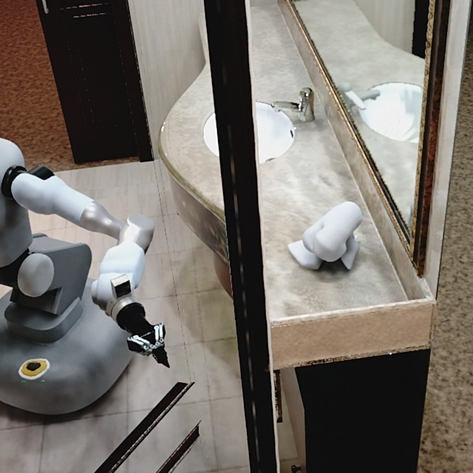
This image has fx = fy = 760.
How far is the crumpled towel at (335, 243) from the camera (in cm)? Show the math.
True size ≈ 20.2 cm
Edge pixels: (306, 268), (362, 221)
Apparent size = sqrt((362 - 306)^2 + (268 - 221)^2) = 73 px
Distance from the camera = focal length * true size / apparent size = 760 * 20.2 / 73 = 210.3 cm
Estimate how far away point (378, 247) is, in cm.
216.6
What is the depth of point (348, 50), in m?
2.29
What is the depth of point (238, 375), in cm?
287.2
